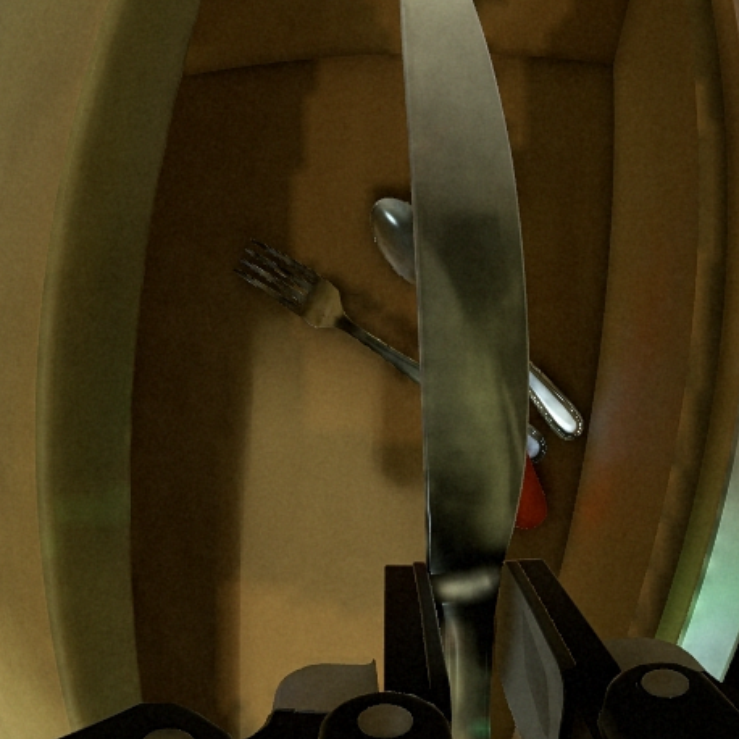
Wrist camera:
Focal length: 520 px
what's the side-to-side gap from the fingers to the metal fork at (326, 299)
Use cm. Just about 4.4 cm left.
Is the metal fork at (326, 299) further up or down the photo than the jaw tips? In the photo, the metal fork at (326, 299) appears further up.
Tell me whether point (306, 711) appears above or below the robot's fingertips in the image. Point (306, 711) appears below the robot's fingertips in the image.
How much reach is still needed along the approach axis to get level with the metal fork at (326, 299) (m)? Something like 0.212 m.
